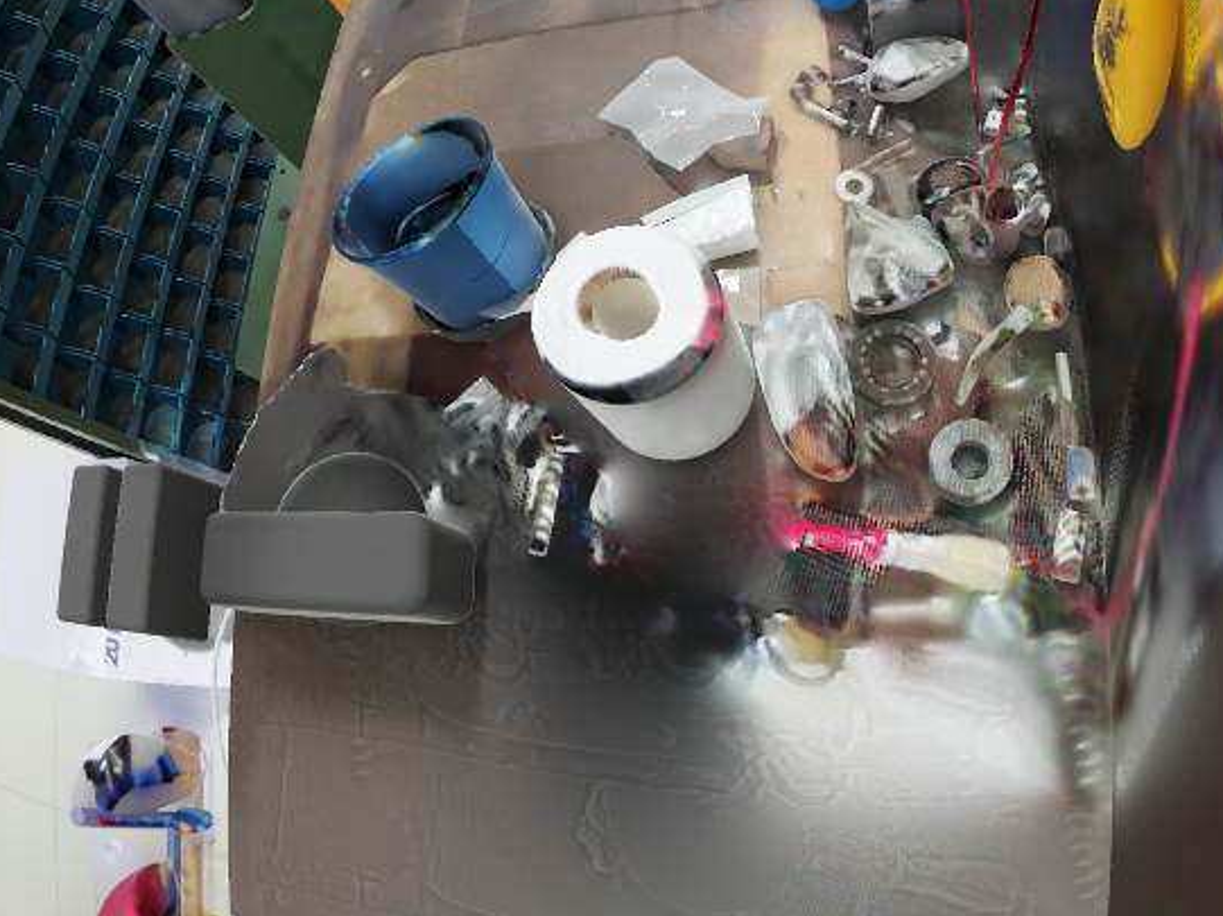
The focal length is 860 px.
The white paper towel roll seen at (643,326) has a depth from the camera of 50.1 cm.
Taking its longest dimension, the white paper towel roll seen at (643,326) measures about 14.8 cm.
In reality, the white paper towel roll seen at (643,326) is 9.9 cm wide.
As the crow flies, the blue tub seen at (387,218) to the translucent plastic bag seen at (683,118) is 21.8 cm.
